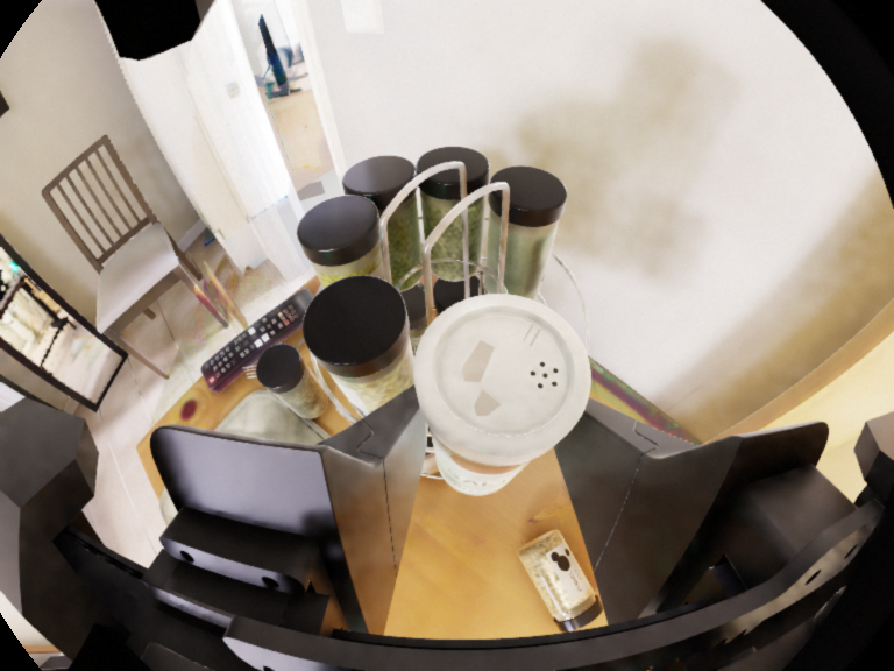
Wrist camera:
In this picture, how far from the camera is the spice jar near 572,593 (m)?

0.233m

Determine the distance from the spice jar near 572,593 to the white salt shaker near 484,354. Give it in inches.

10.7in

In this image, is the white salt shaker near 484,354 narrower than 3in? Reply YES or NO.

YES

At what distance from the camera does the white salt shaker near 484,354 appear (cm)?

8.3cm

